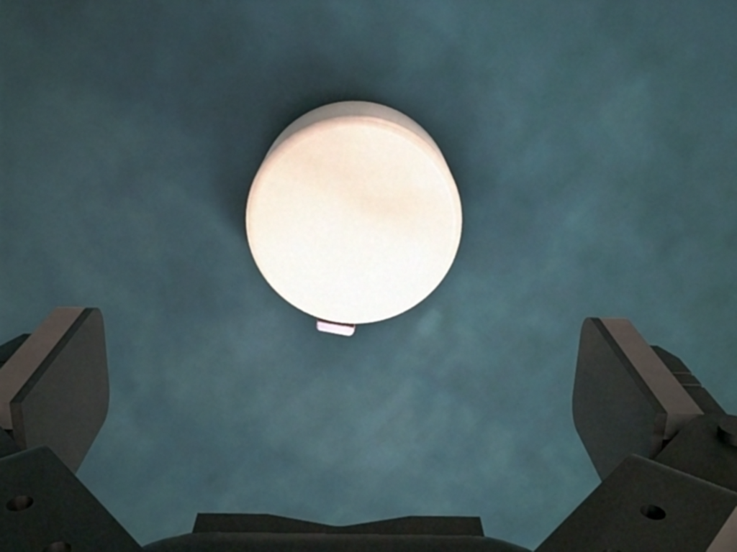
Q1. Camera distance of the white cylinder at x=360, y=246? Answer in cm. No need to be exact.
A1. Somewhere near 21 centimetres.

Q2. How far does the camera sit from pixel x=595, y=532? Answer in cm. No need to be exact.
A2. I'd estimate 8 centimetres.

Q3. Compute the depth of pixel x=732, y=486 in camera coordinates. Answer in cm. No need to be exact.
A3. Roughly 9 centimetres from the viewpoint.

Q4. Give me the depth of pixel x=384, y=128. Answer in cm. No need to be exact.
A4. 20 centimetres or so.

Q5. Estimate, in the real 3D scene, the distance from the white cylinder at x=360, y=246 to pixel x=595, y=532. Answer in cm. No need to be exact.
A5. My estimate is 14 centimetres.

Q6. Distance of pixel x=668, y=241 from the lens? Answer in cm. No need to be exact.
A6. The depth is 24 centimetres.

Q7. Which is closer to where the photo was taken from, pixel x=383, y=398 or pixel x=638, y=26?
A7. That's pixel x=638, y=26.

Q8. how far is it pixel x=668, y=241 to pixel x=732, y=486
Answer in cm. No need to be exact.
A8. The distance is about 15 centimetres.

